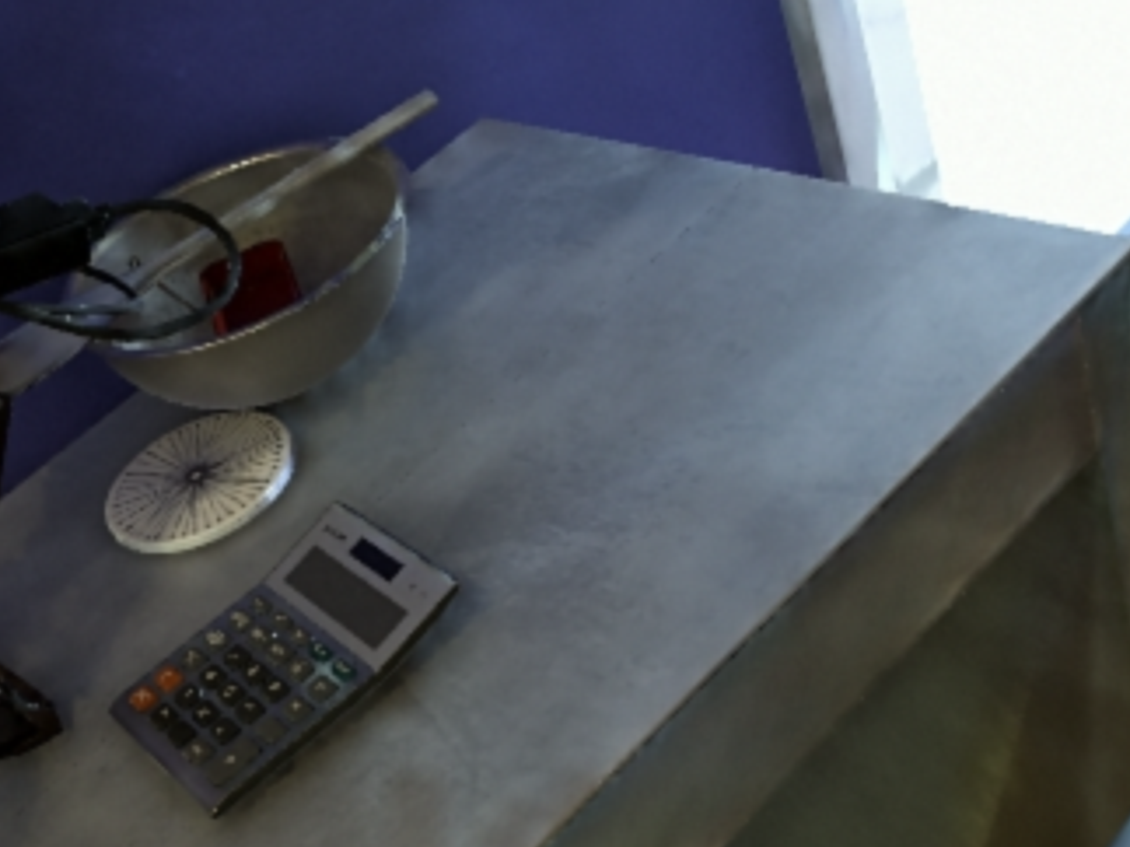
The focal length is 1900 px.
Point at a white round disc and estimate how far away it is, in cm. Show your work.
Location: (215, 463)
Endpoints: (108, 528), (289, 437)
Span in pixels = √((289 - 108)² + (528 - 437)²) = 203 px
Actual span ≈ 10.3 cm
Depth = focal length × actual span / span in pixels = 1900 × 10.3 / 203 = 96.4 cm
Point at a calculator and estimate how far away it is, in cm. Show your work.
Location: (190, 705)
Endpoints: (161, 768), (411, 546)
Span in pixels = √((411 - 161)² + (768 - 546)²) = 334 px
Actual span ≈ 14.5 cm
Depth = focal length × actual span / span in pixels = 1900 × 14.5 / 334 = 82.5 cm
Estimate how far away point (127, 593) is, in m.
0.931
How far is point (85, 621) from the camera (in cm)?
92.6
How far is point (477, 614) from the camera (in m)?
0.823
